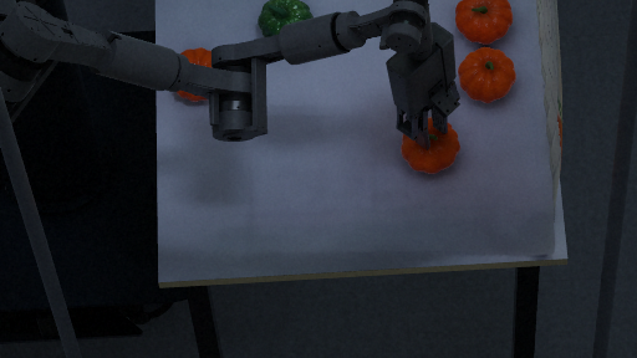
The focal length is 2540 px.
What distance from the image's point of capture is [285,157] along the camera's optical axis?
146.79 inches

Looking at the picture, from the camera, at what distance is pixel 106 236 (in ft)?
13.870

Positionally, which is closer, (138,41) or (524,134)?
(138,41)

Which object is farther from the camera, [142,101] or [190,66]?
[142,101]

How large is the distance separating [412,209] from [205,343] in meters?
0.441

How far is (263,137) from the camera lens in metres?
3.747

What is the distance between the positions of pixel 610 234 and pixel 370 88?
0.498 m

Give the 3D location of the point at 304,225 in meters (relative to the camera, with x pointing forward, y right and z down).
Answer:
(3.671, -0.021, 0.067)

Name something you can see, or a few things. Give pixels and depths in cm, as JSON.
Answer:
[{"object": "orange pumpkin", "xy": [490, 72], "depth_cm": 372.0}]

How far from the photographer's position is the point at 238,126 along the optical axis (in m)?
3.463

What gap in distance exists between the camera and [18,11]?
323.2 cm

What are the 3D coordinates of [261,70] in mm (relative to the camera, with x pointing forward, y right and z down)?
(3489, -78, -149)

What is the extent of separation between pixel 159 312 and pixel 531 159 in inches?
37.30

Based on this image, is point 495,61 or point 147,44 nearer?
point 147,44

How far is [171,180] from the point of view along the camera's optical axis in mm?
3718

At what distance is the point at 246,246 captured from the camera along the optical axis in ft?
12.004

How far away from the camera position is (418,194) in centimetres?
368.7

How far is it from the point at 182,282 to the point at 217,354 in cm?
33.3
